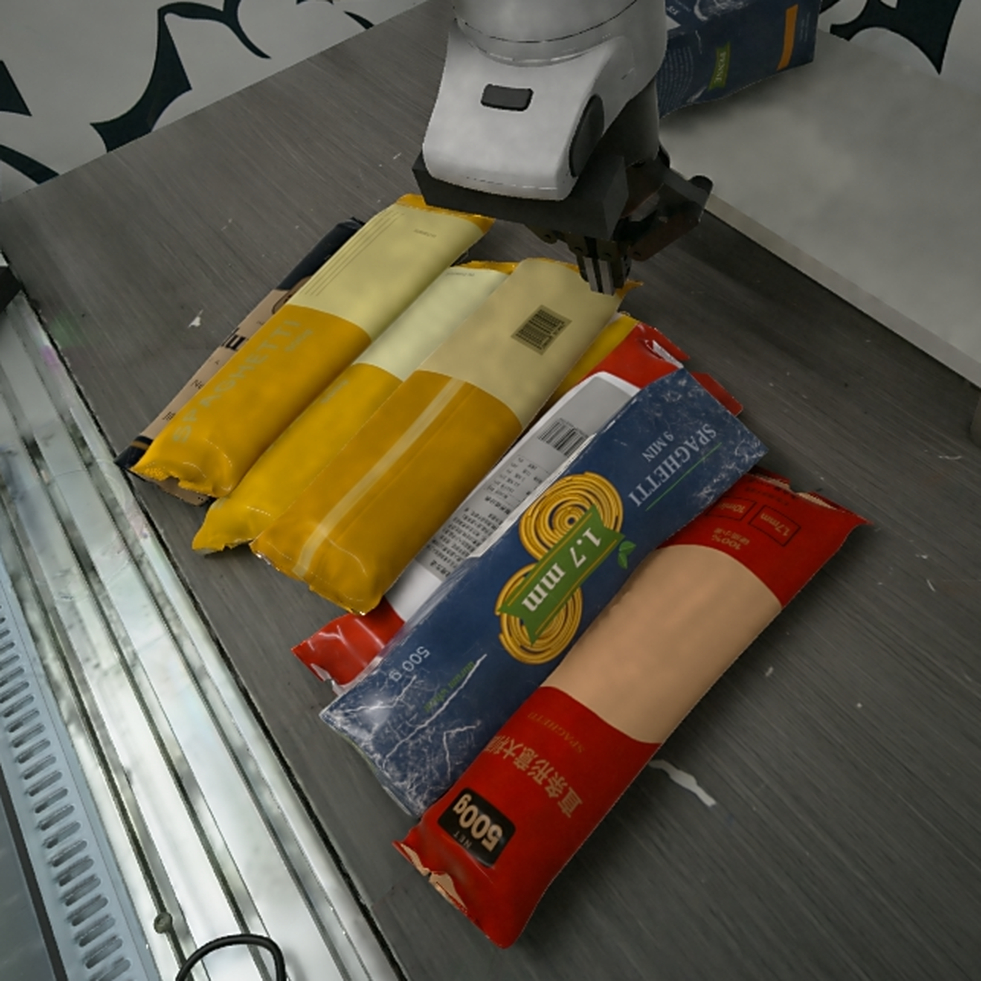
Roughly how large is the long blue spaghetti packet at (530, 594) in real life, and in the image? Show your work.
True size ≈ 26.5 cm
Edge pixels: (369, 765), (715, 399)
Apparent size = √((715 − 369)² + (765 − 399)²) = 504 px
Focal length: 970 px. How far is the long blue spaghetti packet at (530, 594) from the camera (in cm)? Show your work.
Depth = focal length × true size ÷ apparent size = 970 × 26.5 ÷ 504 = 51.0 cm
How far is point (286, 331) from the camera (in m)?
0.654
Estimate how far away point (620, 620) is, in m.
0.475
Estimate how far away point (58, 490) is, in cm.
66.8
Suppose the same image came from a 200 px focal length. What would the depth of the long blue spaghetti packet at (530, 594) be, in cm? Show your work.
Depth = focal length × true size ÷ apparent size = 200 × 26.5 ÷ 504 = 10.5 cm
